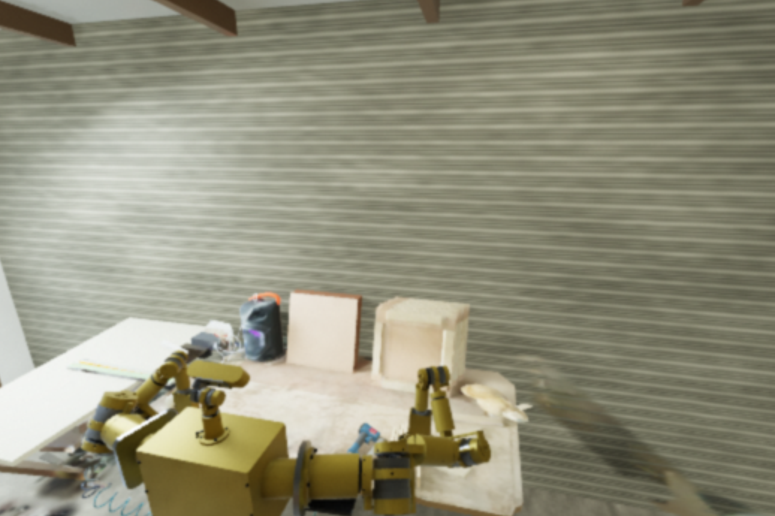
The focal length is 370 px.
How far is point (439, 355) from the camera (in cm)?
201.4
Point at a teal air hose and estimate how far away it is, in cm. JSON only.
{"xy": [100, 467], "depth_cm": 189.7}
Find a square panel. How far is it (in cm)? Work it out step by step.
Pixel: (325, 323)
Opposite edges: (318, 367), (325, 296)
Size in the image = √((325 − 318)² + (367 − 296)²) = 71 px
Actual size ≈ 44.9 cm
Distance from the camera = focal length × actual size ÷ size in the image = 370 × 44.9 ÷ 71 = 234.0 cm
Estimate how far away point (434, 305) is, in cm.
211.6
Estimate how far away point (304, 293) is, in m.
2.31
